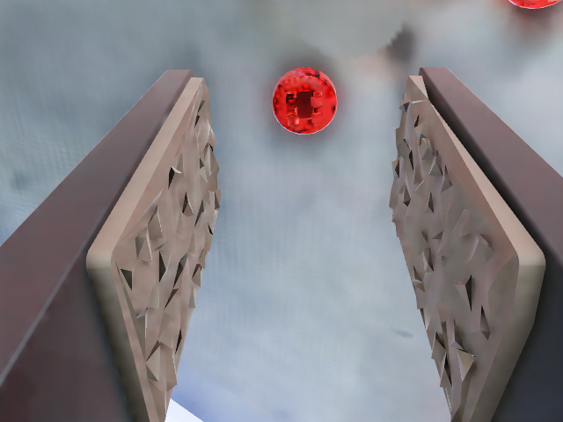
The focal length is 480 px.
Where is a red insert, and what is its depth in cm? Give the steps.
Position in the image: (325, 111)
Opposite edges: (304, 67), (304, 134)
Span in pixels = 134 - 67 = 67 px
Real span: about 1.3 cm
Distance from the camera = focal length * real span / span in pixels = 480 * 1.3 / 67 = 9.3 cm
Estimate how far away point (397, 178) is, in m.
0.08
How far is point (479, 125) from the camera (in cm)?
5.4
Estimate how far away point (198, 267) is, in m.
0.07
